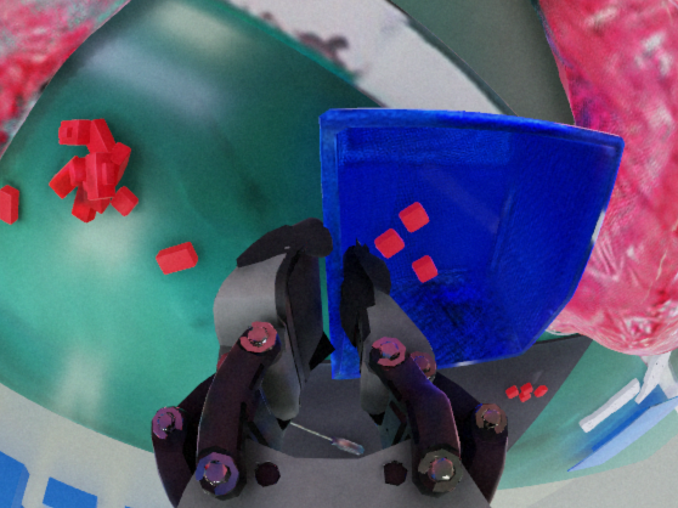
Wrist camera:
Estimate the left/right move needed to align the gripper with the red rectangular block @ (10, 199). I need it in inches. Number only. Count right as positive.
-7
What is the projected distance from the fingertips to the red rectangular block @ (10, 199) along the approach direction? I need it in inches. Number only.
1
